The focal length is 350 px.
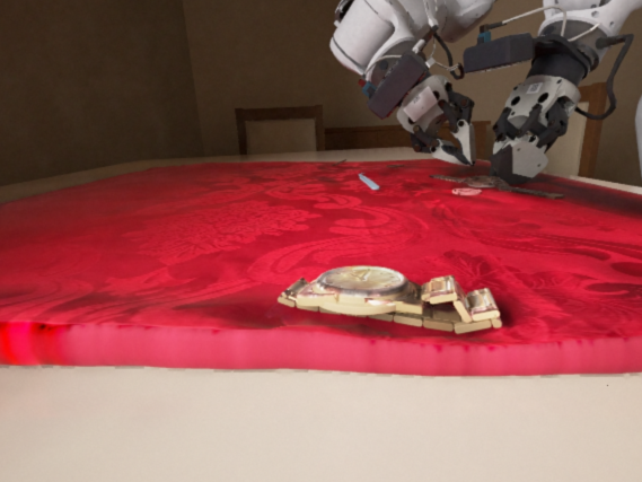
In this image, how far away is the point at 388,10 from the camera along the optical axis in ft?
1.478

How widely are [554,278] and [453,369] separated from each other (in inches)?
3.98

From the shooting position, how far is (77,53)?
133.5cm

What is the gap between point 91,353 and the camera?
0.420ft

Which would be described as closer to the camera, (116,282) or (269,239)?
(116,282)

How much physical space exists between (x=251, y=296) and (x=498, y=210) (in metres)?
0.254

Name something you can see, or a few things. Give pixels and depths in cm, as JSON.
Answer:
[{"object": "gold wristwatch", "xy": [380, 301], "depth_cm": 12.8}, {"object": "silver wristwatch", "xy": [486, 181], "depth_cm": 41.0}]

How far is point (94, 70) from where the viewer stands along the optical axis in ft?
4.714

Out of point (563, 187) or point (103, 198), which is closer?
point (563, 187)

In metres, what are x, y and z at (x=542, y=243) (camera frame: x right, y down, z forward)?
(0.146, 0.001, 0.230)

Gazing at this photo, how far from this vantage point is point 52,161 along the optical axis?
117.8 centimetres

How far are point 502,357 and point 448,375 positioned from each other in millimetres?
18

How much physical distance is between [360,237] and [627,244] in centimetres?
17.3

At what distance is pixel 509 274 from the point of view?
0.185 metres

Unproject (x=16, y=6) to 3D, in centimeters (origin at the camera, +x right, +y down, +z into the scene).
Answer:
(-90.0, -69.5, 106.1)

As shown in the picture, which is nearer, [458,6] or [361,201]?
[361,201]

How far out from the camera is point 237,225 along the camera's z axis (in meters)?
0.314

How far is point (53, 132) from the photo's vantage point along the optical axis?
1190mm
